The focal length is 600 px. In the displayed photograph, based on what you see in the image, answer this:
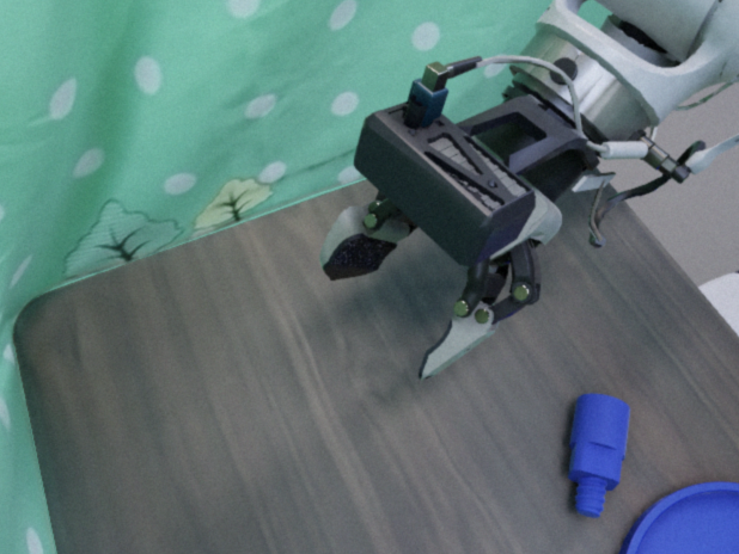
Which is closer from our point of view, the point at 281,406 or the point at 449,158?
the point at 449,158

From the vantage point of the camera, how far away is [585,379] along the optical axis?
535 mm

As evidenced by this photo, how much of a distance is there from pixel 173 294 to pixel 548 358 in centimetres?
35.0

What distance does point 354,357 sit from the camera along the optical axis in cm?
54.3

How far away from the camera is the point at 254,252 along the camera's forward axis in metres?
0.596

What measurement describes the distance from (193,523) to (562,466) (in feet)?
0.974

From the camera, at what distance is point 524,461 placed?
49.9 centimetres

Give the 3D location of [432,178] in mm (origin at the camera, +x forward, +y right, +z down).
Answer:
(213, 22, -35)

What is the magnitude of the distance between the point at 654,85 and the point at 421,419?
0.335 metres

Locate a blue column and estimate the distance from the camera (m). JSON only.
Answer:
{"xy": [594, 414], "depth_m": 0.478}

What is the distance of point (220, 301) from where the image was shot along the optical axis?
22.41 inches

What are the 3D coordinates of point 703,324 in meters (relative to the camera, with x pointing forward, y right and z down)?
(0.563, 0.320, 0.045)

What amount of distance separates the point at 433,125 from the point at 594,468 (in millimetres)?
342

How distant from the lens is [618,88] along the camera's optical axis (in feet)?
0.886

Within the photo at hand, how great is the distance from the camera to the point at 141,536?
470mm

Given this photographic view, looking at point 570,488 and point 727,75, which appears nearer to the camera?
point 727,75

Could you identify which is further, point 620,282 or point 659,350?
point 620,282

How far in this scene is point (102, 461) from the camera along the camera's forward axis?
49.7 centimetres
